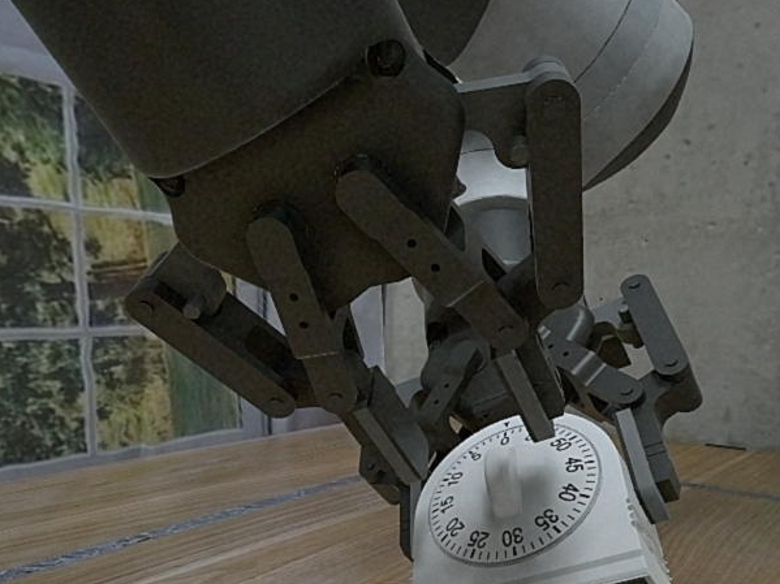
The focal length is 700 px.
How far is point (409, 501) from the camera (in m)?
0.289
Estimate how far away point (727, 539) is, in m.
0.519
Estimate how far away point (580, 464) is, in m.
0.238
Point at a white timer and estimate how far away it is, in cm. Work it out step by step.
Position in the image: (533, 537)
Opposite edges: (411, 565), (647, 517)
Size in the image = √((647 - 411)² + (565 - 517)²) = 241 px
Physical size ≈ 8.0 cm
Distance = focal length · physical size / size in the image = 700 · 8.0 / 241 = 23.2 cm
